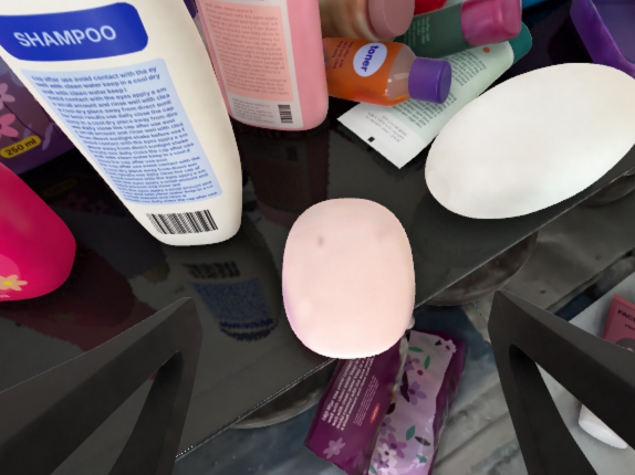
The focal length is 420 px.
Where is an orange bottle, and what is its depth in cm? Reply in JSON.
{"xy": [353, 69], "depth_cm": 25.8}
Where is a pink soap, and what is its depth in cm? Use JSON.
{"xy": [349, 262], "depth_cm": 19.4}
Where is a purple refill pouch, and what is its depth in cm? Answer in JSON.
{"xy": [365, 402], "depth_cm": 40.7}
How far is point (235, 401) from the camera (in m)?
0.191
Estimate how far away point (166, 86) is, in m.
0.140
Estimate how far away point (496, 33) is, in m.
0.249
